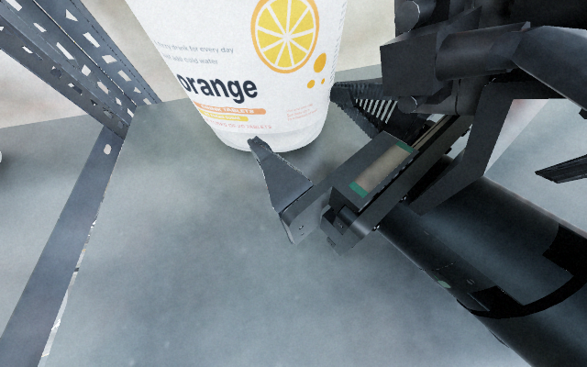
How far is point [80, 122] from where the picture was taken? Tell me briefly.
Close to 0.243 m.
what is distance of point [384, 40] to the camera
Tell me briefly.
I'd estimate 0.572 m.
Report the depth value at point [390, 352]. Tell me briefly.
The camera is 0.114 m from point [390, 352].
